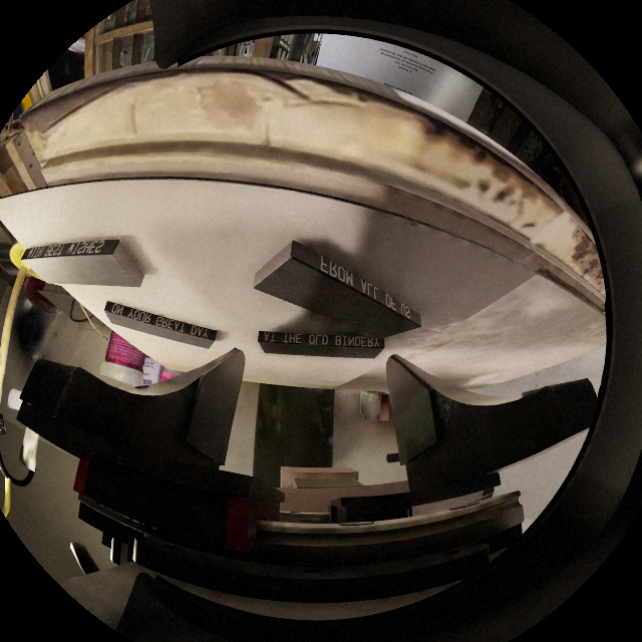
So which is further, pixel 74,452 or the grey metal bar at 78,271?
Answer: grey metal bar at 78,271
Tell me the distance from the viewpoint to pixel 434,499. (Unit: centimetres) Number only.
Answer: 6.3
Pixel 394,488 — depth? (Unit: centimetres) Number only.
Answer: 17.0
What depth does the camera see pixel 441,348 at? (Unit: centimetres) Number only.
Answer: 16.3
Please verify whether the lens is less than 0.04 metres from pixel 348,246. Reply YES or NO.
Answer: NO
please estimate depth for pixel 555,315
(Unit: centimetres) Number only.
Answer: 10.5
